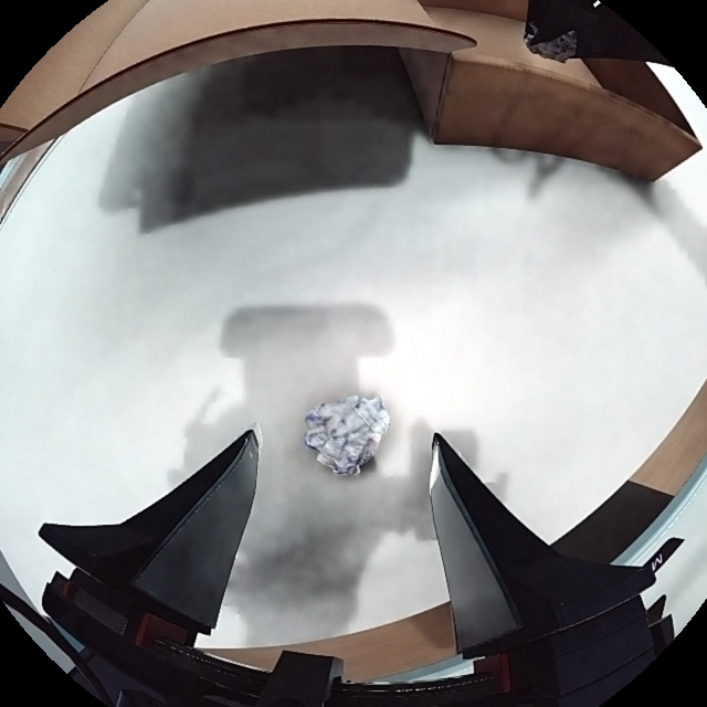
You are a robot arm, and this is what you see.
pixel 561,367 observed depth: 12.2 cm.
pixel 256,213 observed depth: 13.4 cm.
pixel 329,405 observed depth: 10.9 cm.
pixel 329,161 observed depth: 13.1 cm.
